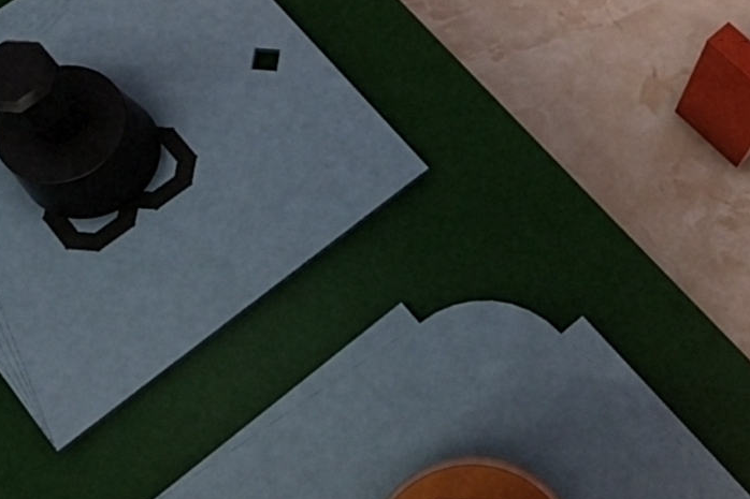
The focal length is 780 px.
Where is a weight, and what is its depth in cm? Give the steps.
Pixel: (54, 109)
Opposite edges: (11, 173), (107, 77)
Size in pixels = √((107 - 11)² + (173 - 77)²) = 136 px
Real size ≈ 4.1 cm
Distance = focal length · real size / size in pixels = 780 · 4.1 / 136 = 23.5 cm
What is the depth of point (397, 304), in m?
0.245
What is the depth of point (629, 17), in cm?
38.2
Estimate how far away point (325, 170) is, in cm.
25.4
